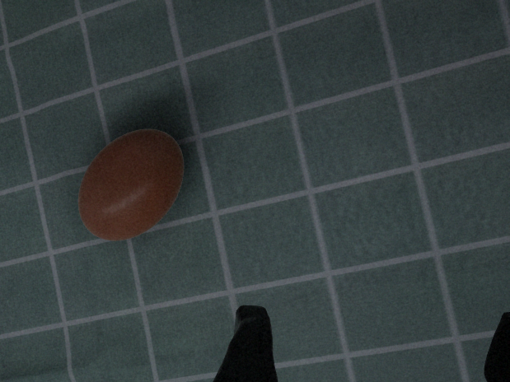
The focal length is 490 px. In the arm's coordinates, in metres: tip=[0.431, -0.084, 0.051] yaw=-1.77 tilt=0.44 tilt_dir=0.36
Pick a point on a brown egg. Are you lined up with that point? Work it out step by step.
Brown egg: pixel (135, 204)
Where the gripper would land: (350, 283)
Error right in the image ≈ -0.093 m
Error up in the image ≈ 0.034 m
Image right, in the arm's axes = (cos(yaw), sin(yaw)) = (cos(-1.77), sin(-1.77)) = (-0.198, -0.980)
Image up, in the arm's axes = (-sin(yaw), cos(yaw)) = (0.980, -0.198)
Move = error right × image right + error up × image up = -0.093 × (-0.198, -0.980) + 0.034 × (0.980, -0.198) = (0.052, 0.084) m
New position = tip + move = (0.431, -0.084) + (0.052, 0.084) = (0.483, 0.000) m
Distance to move = √(0.052² + 0.084²) = 0.099 m
Lined up (within 0.02 m)? 0.099 ≥ 0.02, so no
